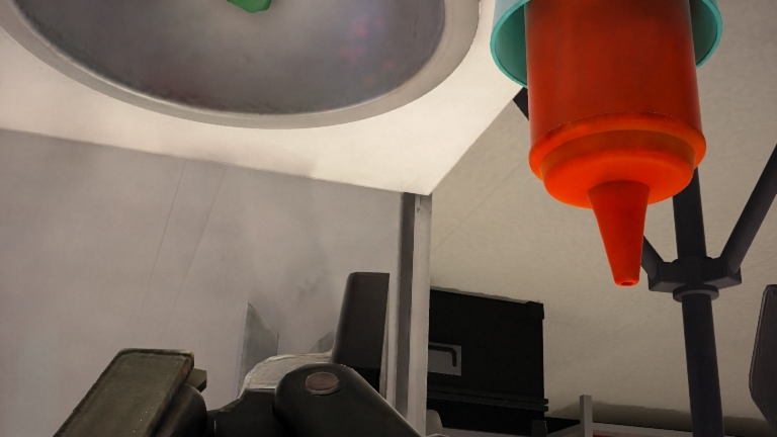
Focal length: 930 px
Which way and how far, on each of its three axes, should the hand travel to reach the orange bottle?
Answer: 1.6 cm right; 2.9 cm up; 1.6 cm forward
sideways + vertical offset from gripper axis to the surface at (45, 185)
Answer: 18.6 cm left; 4.7 cm down
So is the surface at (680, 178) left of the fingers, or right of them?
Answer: right
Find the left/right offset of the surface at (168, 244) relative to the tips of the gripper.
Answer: 13.5 cm left
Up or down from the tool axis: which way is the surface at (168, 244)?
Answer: down
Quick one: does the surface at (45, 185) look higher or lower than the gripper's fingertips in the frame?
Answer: higher
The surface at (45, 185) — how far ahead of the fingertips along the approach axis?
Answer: 22.0 cm
